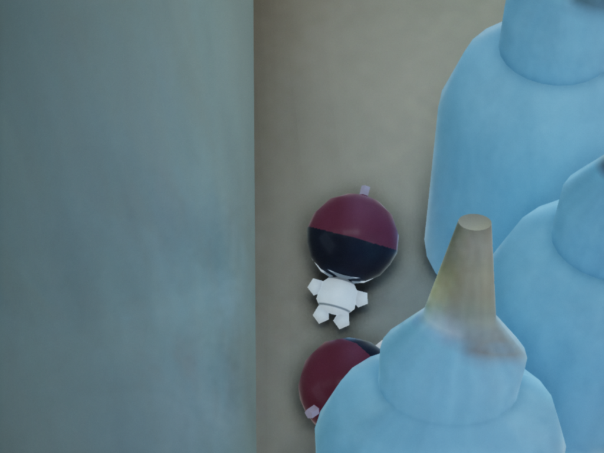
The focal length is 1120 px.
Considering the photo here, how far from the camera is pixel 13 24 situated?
0.09 meters

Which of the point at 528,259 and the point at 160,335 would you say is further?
the point at 528,259

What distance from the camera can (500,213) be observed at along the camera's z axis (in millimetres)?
223

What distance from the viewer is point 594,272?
0.18 metres

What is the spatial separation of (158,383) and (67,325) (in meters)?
0.04

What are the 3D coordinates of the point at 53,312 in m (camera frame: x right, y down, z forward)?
(-0.022, 0.008, 0.099)

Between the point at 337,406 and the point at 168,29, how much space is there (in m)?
0.06

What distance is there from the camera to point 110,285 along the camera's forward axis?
4.74 inches

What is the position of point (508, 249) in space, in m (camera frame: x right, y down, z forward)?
(0.035, 0.004, 0.189)

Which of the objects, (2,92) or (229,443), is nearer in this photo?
(2,92)

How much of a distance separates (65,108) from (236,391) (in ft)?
0.38

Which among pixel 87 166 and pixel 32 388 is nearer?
pixel 32 388

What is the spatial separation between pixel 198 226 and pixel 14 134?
9.4 centimetres

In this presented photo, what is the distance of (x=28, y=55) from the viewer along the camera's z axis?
0.10 metres

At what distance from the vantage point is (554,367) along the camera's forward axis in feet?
0.62

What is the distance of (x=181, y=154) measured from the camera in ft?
0.57

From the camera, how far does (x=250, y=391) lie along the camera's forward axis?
23.8 cm
